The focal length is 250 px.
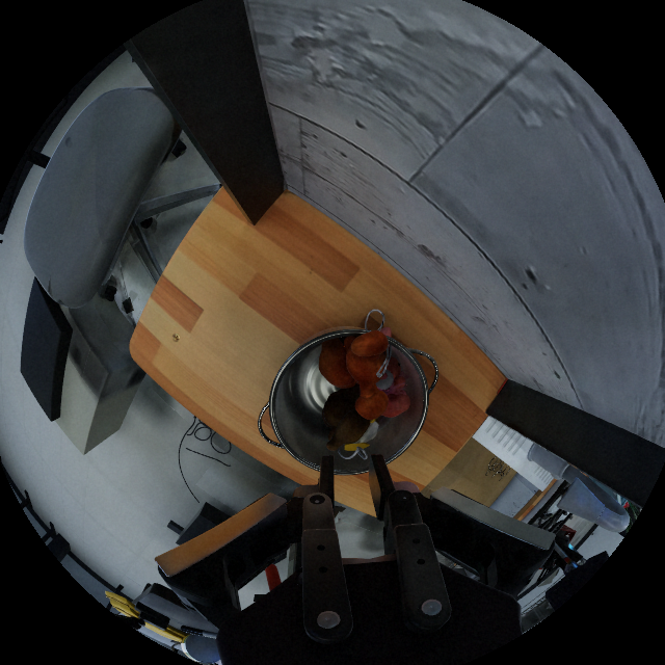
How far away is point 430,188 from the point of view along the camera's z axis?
0.092 m

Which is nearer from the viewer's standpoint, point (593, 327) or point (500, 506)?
point (593, 327)

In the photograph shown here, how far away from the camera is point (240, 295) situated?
0.218 m

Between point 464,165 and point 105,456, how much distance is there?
66.55 inches

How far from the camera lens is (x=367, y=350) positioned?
0.508 ft

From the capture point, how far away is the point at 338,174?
0.131 metres

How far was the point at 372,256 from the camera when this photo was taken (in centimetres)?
22.1

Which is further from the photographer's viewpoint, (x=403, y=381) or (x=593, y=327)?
(x=403, y=381)

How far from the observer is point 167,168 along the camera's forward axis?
69.0 centimetres

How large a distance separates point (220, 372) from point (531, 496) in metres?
0.614

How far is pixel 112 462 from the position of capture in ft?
2.717

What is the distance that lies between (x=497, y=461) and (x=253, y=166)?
59.5cm

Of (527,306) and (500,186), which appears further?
(527,306)

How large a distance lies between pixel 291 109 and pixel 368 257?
15.0cm

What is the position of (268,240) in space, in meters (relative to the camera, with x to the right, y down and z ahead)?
(-0.060, -0.086, 0.214)

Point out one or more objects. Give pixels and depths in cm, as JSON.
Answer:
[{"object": "orange plush toy", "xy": [341, 358], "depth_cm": 18.9}]

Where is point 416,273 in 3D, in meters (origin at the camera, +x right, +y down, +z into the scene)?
(0.072, -0.050, 0.199)

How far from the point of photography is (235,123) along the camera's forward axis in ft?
0.286
